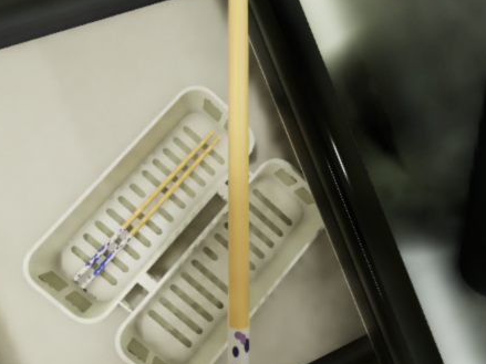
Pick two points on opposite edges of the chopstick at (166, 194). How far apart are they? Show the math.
True size ~ 23.3 cm
Edges: (81, 288), (220, 137)
Size in pixels = sqrt((220 - 81)**2 + (288 - 137)**2) = 205 px
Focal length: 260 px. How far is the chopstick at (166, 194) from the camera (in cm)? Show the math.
Distance = focal length * true size / size in pixels = 260 * 23.3 / 205 = 29.6 cm
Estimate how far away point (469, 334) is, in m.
0.137
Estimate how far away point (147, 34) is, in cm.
31.1
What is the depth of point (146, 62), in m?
0.310
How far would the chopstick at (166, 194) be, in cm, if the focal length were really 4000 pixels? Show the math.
Distance = focal length * true size / size in pixels = 4000 * 23.3 / 205 = 454.6 cm
